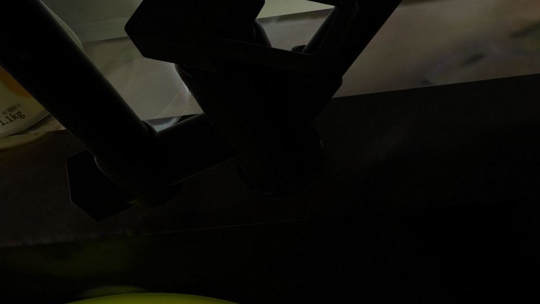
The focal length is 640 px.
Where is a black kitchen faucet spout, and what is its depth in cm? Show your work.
Location: (3, 25)
Edges: (9, 75), (58, 21)
Size in the image = √((58 − 9)² + (75 − 21)²) = 73 px
Real size ≈ 2.6 cm
Distance = focal length × real size / size in the image = 640 × 2.6 / 73 = 22.8 cm
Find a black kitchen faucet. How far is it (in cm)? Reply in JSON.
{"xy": [289, 152], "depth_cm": 31.4}
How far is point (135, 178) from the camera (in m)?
0.29
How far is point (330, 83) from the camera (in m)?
0.29
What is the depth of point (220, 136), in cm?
30.1
